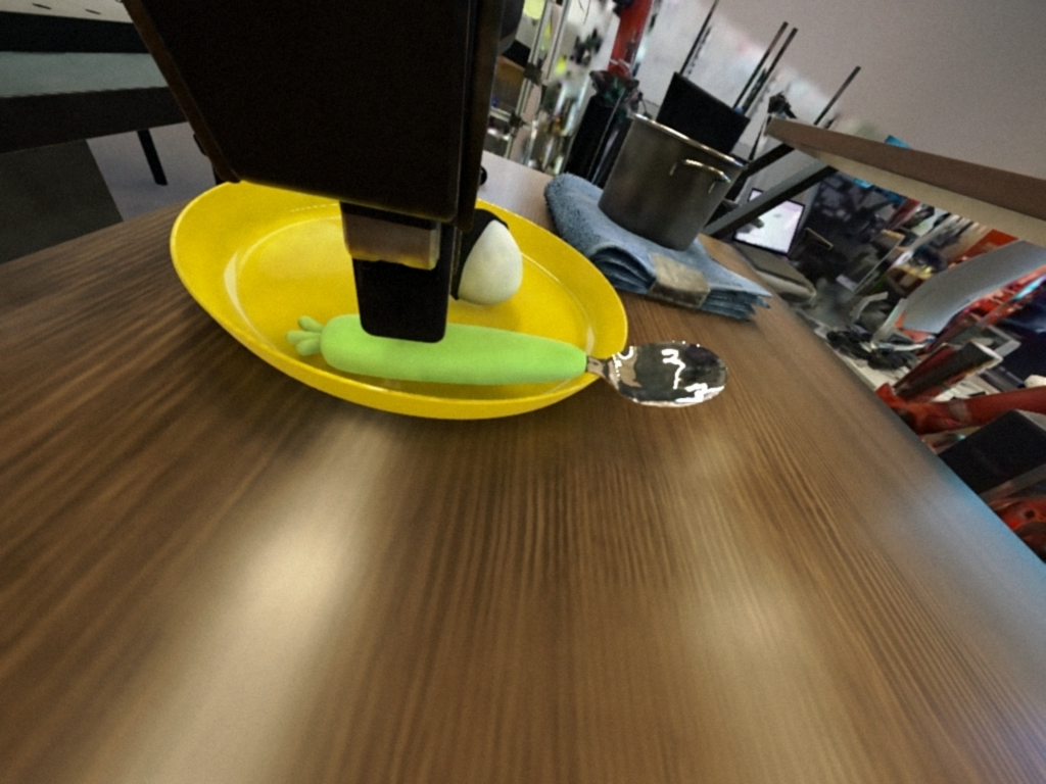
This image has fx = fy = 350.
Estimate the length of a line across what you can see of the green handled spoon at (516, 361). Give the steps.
Actual span ≈ 15.1 cm
Edge pixels: (288, 342), (727, 379)
Span in the image = √((727 - 288)² + (379 - 342)²) = 441 px
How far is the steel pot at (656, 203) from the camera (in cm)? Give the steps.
Actual span ≈ 8.6 cm
Edge pixels: (614, 164), (714, 211)
Span in the image = √((714 - 614)² + (211 - 164)²) = 110 px
Depth = focal length × actual span / span in the image = 350 × 8.6 / 110 = 27.4 cm
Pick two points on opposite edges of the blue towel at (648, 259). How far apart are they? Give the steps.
Actual span ≈ 19.3 cm
Edge pixels: (545, 205), (753, 314)
Span in the image = √((753 - 545)² + (314 - 205)²) = 235 px
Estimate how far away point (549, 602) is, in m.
0.090
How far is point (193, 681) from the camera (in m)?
0.063
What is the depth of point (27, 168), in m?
0.187
